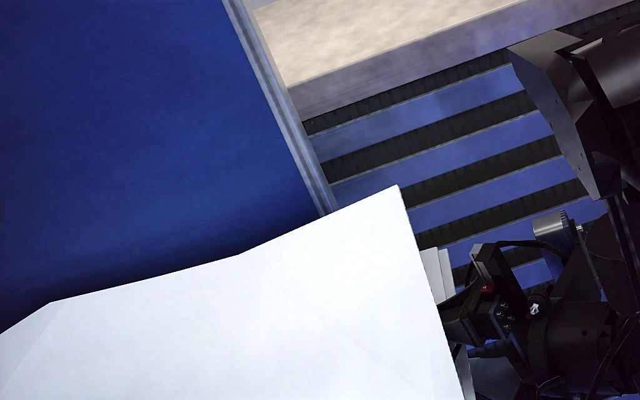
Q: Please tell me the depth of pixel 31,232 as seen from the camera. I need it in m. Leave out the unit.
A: 0.835
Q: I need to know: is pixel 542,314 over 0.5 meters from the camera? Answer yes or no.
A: Yes
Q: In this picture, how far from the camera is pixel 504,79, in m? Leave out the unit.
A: 0.838
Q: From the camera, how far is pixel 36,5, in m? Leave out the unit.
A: 0.731
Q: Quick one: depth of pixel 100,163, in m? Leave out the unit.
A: 0.806
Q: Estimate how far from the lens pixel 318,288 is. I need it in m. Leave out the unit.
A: 0.779
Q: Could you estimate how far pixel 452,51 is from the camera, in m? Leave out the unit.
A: 0.820
